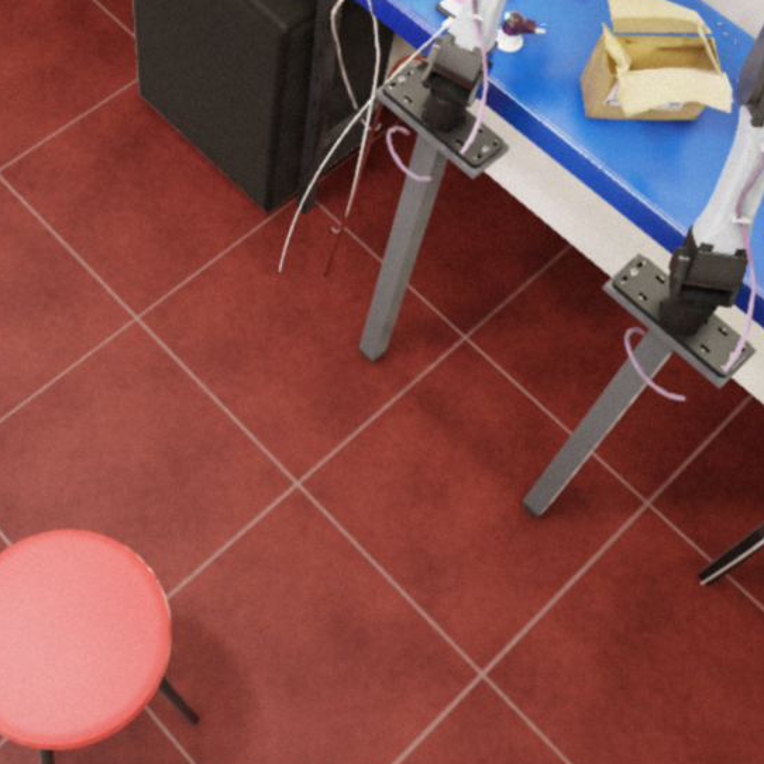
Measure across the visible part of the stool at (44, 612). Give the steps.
Actual span ≈ 31.9 cm
Edges: (4, 549), (119, 729)
Span in the image = √((119 - 4)² + (729 - 549)²) = 214 px
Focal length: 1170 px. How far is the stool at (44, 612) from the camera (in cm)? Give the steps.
Depth = focal length × actual span / span in the image = 1170 × 31.9 / 214 = 174.4 cm
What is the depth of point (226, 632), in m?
2.20
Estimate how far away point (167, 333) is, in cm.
249.9
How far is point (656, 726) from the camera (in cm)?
215.5
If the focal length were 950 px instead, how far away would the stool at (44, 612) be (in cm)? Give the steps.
Depth = focal length × actual span / span in the image = 950 × 31.9 / 214 = 141.6 cm
